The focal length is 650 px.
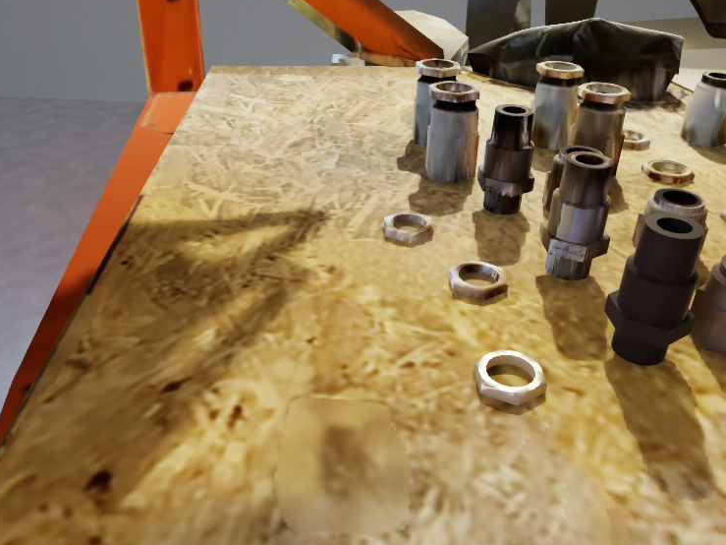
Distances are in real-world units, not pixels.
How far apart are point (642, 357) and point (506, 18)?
620 millimetres

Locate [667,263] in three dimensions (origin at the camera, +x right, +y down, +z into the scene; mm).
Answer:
(96, -3, 199)

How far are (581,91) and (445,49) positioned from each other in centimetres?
33.1

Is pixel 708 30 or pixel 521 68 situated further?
pixel 708 30

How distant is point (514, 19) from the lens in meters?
0.742

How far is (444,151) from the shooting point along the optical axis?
345mm

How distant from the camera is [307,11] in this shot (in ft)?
1.747

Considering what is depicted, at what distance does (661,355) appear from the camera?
0.219 meters

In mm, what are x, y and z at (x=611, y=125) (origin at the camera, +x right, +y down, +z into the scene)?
(134, -79, 341)

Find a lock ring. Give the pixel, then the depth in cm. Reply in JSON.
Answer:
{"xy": [583, 90], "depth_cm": 34.2}

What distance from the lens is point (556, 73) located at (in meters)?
0.375

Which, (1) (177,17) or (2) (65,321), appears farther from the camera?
(1) (177,17)

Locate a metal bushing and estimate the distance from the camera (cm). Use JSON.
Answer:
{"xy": [589, 209], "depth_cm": 24.7}

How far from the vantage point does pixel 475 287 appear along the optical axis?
0.255 m

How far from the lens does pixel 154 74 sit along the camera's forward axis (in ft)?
1.777

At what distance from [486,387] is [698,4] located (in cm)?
65.7

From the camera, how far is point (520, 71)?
51.0 centimetres

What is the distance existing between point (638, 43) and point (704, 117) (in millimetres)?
108

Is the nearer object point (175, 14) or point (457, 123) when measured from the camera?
point (457, 123)
